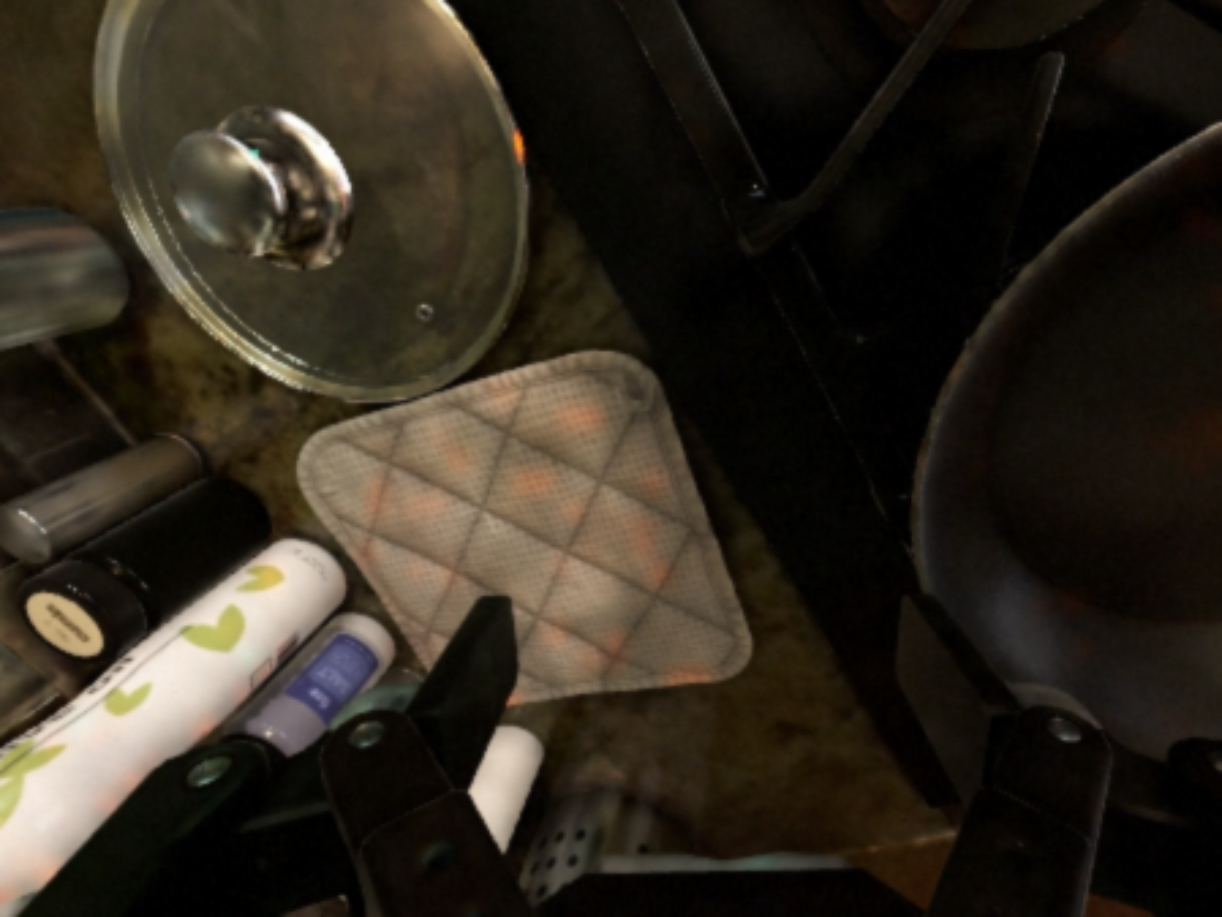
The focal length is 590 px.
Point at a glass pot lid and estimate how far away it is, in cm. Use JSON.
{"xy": [284, 47], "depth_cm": 21.5}
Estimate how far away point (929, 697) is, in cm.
11.5
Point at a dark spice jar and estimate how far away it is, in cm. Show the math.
Position in the image: (189, 526)
Opposite edges: (147, 511), (207, 590)
Apparent span = √((207 - 147)² + (590 - 511)²) = 99 px
Actual span ≈ 4.9 cm
Distance = focal length · actual span / apparent span = 590 · 4.9 / 99 = 29.2 cm
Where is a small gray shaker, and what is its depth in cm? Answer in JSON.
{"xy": [66, 507], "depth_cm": 27.1}
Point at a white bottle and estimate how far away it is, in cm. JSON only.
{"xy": [202, 670], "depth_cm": 26.5}
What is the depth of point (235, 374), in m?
0.30
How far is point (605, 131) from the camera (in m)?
0.23
